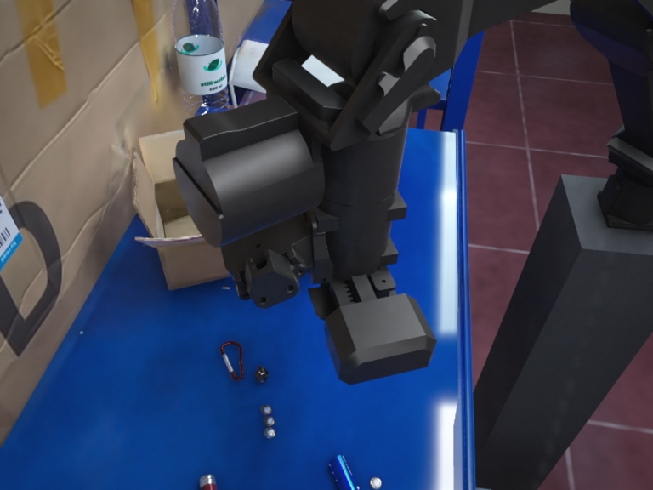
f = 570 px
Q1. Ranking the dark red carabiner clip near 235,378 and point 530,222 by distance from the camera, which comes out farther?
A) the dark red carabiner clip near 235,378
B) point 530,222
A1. B

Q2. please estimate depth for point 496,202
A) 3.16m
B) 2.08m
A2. B

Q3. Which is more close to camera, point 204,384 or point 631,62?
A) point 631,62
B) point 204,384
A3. A

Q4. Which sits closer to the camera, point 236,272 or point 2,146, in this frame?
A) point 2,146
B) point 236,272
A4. B

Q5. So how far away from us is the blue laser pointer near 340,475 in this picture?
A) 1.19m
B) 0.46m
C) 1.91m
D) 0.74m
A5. B

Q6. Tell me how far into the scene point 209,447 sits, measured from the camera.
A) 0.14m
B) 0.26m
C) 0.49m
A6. C

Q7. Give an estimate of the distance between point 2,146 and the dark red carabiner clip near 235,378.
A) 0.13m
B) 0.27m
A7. B

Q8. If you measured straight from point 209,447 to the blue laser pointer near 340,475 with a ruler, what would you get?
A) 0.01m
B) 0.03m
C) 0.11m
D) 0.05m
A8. C

